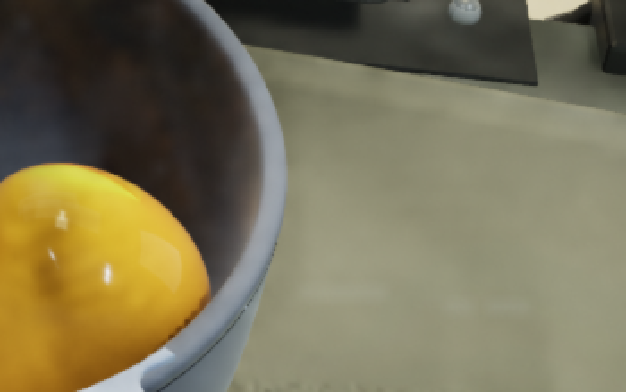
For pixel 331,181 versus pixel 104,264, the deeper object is pixel 331,181.
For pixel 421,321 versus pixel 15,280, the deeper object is pixel 421,321.
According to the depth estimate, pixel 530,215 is 46.7cm from the camera.
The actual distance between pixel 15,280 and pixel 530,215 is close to 13.0cm.
